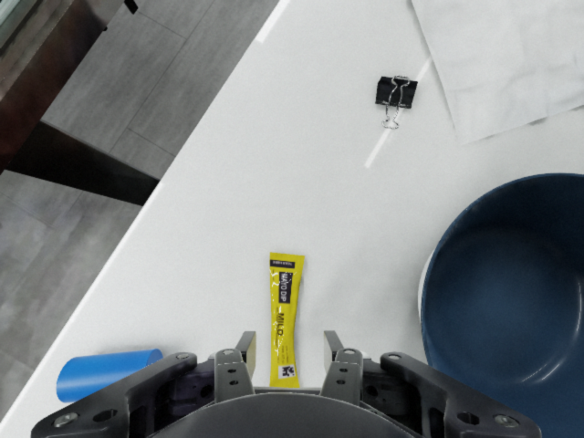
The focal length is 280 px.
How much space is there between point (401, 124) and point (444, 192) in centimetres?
6.9

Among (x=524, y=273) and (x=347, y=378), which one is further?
(x=524, y=273)

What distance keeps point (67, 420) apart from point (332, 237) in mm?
186

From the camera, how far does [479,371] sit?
0.214 meters

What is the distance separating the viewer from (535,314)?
0.219 metres

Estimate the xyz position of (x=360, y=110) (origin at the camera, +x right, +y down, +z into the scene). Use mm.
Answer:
(60, -94, 242)

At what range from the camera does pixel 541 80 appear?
0.245 m

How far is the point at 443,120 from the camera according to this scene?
0.242 meters

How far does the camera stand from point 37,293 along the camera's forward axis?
1054 millimetres

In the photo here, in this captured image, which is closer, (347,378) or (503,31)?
(347,378)

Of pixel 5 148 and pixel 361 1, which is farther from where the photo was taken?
pixel 5 148

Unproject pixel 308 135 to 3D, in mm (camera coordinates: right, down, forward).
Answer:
(14, -72, 240)

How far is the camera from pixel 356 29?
25.0cm

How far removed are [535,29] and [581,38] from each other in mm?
43

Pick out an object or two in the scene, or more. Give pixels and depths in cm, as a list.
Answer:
- black binder clip (394, 97): 23.8 cm

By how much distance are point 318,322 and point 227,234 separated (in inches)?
4.01

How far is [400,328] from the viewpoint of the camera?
0.734ft

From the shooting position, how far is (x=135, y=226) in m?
0.231
